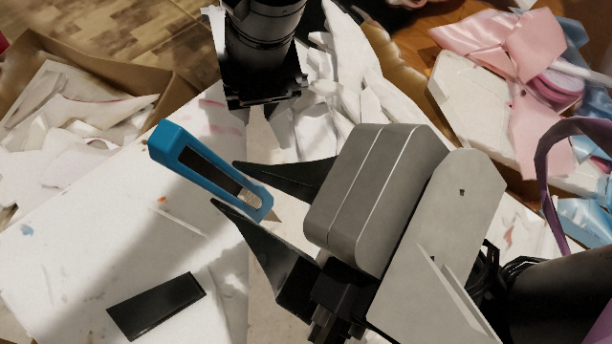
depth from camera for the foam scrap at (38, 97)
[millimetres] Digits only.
729

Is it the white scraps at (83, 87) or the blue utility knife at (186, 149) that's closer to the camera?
blue utility knife

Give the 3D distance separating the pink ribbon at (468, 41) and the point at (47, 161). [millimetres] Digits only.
776

